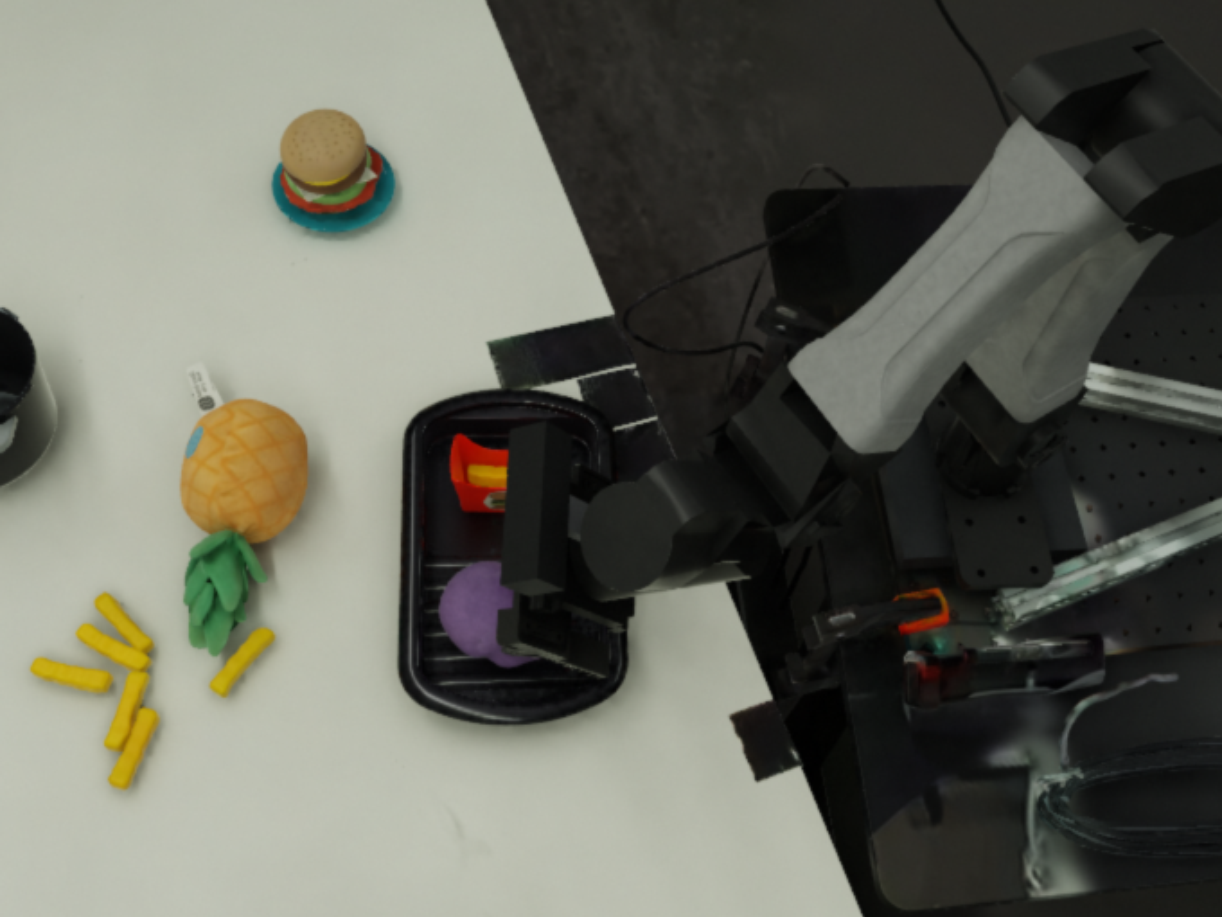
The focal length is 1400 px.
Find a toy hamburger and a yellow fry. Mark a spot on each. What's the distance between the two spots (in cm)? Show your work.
Toy hamburger: pixel (338, 155), depth ≈ 109.3 cm
Yellow fry: pixel (241, 655), depth ≈ 94.2 cm
Difference in the image plane ≈ 36.6 cm
Depth difference = 109.3 − 94.2 = 15.1 cm
Total distance = √(difference in the image plane² + depth difference²) = √(36.6² + 15.1²) = 39.6 cm
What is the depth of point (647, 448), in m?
1.075
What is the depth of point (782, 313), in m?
1.091
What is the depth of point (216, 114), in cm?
118.5
